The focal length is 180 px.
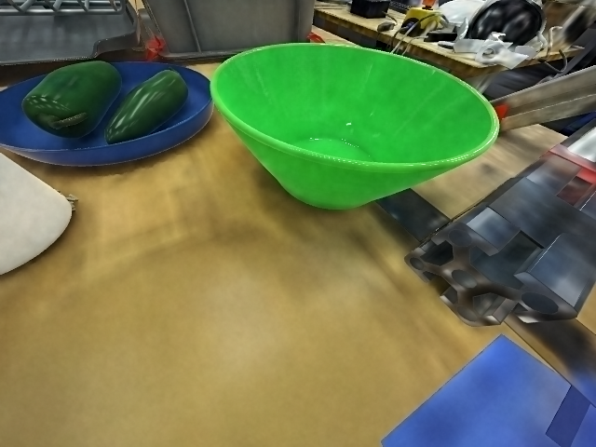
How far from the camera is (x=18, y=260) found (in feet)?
0.314

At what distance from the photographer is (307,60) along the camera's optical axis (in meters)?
0.149

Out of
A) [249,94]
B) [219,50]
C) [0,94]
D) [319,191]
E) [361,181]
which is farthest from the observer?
[219,50]

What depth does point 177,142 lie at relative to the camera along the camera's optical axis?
0.161 meters

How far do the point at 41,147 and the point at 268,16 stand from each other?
0.361 meters

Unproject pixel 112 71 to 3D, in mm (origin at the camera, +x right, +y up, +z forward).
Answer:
(-203, 166, 194)

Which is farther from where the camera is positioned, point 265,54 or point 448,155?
point 265,54

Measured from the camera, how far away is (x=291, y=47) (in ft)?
0.463

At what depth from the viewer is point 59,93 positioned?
0.454ft

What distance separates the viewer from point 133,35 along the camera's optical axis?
0.253 m

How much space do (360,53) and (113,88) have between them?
0.251 meters

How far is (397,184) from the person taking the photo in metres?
0.076

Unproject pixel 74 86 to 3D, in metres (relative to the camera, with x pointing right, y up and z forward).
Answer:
(-0.190, 0.117, 0.151)

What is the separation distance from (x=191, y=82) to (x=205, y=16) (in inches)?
5.30

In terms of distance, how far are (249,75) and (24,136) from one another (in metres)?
0.212

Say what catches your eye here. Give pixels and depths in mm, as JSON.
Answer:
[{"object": "green vegetable", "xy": [72, 101], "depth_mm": 142}, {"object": "bright green bowl", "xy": [385, 120], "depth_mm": 156}]

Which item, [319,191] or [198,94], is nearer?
[319,191]

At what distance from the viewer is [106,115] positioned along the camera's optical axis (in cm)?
18.4
